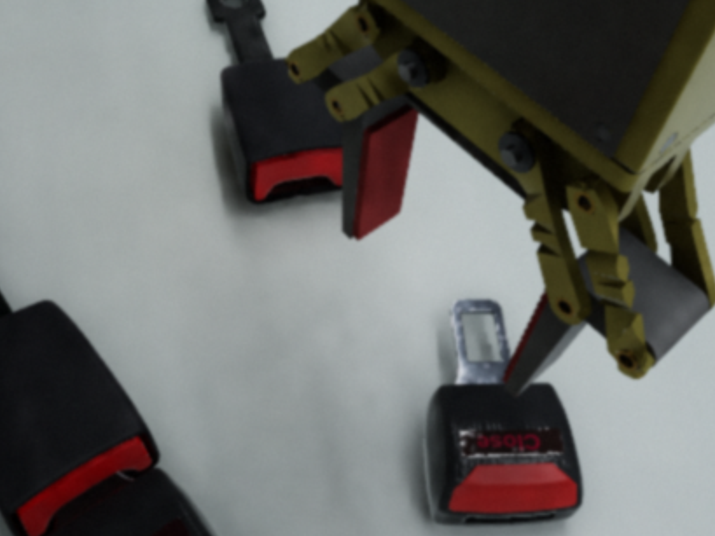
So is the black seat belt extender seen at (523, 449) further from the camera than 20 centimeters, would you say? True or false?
True
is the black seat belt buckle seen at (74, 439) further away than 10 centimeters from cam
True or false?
True
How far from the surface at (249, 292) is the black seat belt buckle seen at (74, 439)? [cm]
A string stretched from the black seat belt buckle seen at (74, 439) to the surface at (249, 292) would measure 9.9 centimeters.
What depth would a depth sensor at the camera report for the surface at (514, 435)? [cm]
The camera sees the surface at (514, 435) at a depth of 27.8 centimeters.
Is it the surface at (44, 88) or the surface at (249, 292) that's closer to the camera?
The surface at (44, 88) and the surface at (249, 292) differ in depth, and the closer of them is the surface at (249, 292).
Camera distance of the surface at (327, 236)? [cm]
Relative to the camera, the surface at (327, 236) sits at a depth of 35.8 centimeters.
